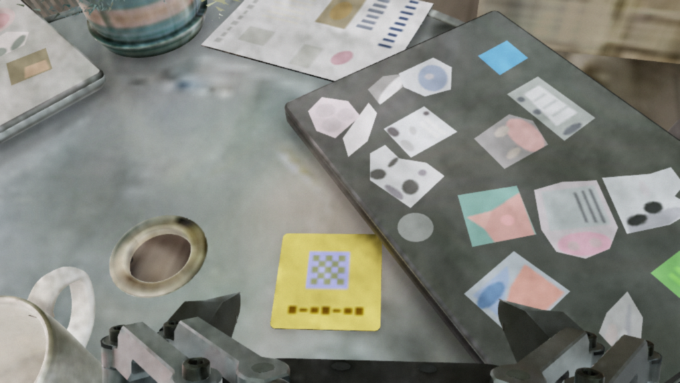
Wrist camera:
Tell the distance of the fingers tips to the round ring located at (x=166, y=224). Report lengths in metres. Roughly is fine. Tell me briefly.
Looks like 0.29 m.
Side offset from my fingertips to the point at (x=581, y=222) (metres)? Roughly is fine. Tell me briefly.
Close to 0.16 m right.
Where does the point at (x=151, y=290) sit laterally compared with the fingertips (metres)? Roughly is fine. Tell me briefly.
About 0.15 m left, I think.
